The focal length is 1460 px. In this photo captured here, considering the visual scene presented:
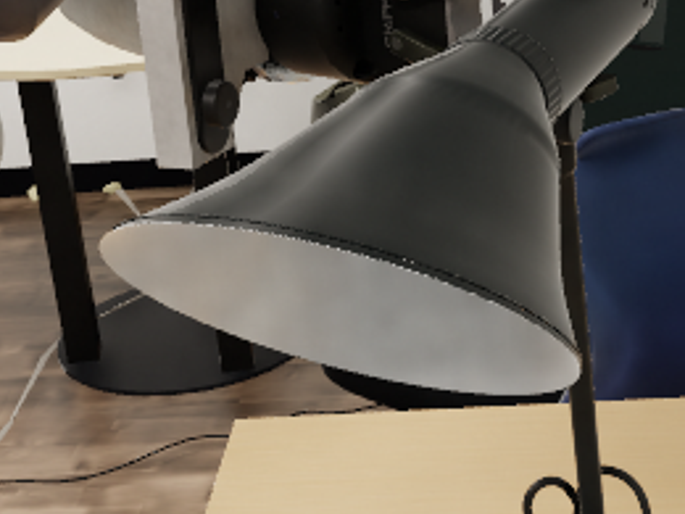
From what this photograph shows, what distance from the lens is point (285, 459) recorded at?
1225 mm

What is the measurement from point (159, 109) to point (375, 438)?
25.33 inches

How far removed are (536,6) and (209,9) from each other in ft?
0.550

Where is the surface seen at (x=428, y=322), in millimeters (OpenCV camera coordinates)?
(29, 22, 504)

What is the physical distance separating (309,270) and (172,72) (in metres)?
0.169

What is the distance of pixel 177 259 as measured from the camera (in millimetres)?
467

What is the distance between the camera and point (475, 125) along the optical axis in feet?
1.450

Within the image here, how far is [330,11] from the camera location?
25.40 inches

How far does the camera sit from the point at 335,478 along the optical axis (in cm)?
119.0

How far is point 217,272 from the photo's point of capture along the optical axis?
0.483 m

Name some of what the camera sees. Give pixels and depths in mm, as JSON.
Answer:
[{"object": "black desk lamp", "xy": [488, 283], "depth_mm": 377}]

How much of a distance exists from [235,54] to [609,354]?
1164 mm

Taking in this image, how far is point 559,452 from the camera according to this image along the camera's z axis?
119.1 cm

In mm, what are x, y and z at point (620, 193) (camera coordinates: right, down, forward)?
(333, -76, 1742)

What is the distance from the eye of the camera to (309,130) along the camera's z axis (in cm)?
44.5
